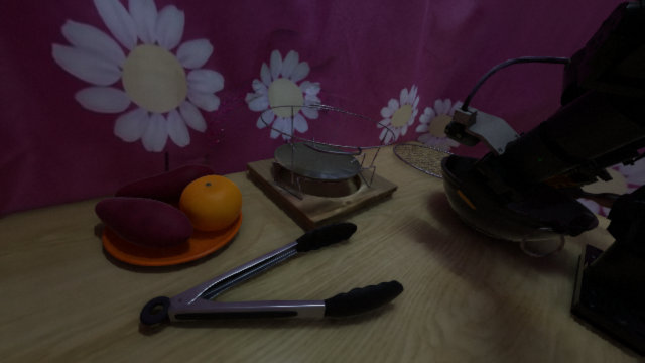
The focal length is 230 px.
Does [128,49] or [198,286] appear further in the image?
[128,49]

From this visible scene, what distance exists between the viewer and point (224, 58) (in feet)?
1.18

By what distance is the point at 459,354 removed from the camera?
230 mm

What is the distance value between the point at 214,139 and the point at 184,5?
0.614 ft

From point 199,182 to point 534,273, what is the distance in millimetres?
499

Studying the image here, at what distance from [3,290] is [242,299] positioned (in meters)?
0.21

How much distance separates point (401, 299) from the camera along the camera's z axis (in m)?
0.27

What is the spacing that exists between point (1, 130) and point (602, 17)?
104.3 centimetres

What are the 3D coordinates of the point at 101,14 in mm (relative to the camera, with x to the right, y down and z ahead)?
(-227, -171, 241)

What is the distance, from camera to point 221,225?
0.986ft

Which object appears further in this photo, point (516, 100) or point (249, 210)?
point (516, 100)

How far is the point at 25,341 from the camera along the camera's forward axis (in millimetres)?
183

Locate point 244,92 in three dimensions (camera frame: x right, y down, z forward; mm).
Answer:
(-136, -155, 408)

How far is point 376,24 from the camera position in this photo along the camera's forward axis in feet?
1.72

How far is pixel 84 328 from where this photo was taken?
197 mm

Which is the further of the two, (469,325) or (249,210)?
(249,210)

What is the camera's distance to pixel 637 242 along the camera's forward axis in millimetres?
290
